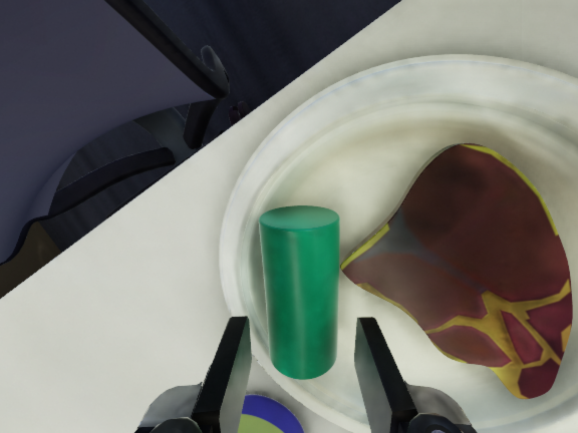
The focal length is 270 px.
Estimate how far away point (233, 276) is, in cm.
11.1
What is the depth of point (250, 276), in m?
0.113
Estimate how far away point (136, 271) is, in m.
0.150
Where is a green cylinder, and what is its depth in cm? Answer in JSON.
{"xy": [311, 279], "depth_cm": 8.7}
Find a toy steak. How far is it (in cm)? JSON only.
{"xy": [483, 297], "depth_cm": 9.1}
